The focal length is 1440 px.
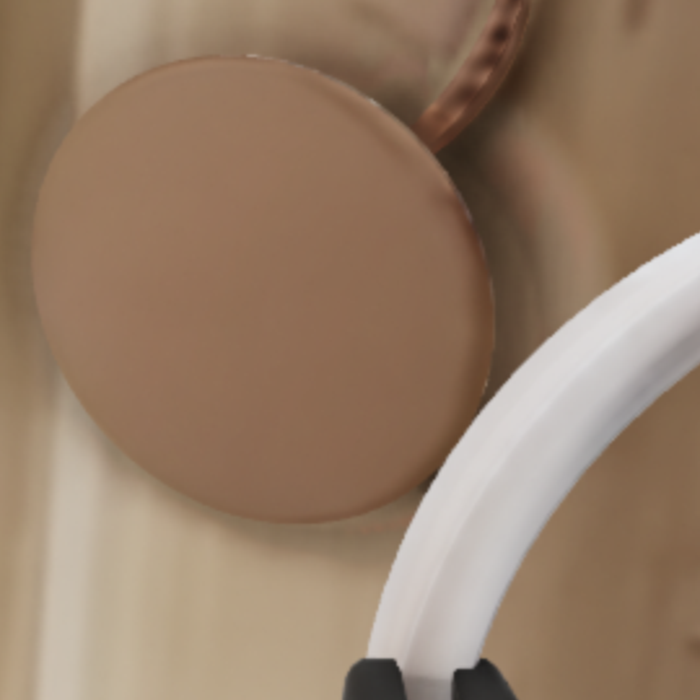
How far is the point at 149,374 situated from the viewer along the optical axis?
23.1 centimetres

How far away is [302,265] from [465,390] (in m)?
0.030

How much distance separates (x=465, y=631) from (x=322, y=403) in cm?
12.5

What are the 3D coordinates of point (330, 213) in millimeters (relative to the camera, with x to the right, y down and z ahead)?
(-3, -19, 211)

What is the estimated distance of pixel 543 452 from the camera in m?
0.097

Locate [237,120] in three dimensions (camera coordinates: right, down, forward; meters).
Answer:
(-0.016, -0.033, 0.210)

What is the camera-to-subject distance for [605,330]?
98 millimetres

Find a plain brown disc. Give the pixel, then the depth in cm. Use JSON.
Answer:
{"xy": [302, 382], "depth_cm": 22.3}

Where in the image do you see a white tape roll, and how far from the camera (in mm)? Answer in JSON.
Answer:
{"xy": [550, 408], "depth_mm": 97}

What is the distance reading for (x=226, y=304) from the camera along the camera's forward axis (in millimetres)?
222

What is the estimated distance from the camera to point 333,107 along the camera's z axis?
205 mm

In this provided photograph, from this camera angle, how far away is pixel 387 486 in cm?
22.5

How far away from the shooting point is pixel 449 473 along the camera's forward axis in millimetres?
107

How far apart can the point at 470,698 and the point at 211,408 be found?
137 mm

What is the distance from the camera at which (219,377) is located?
22.7 cm
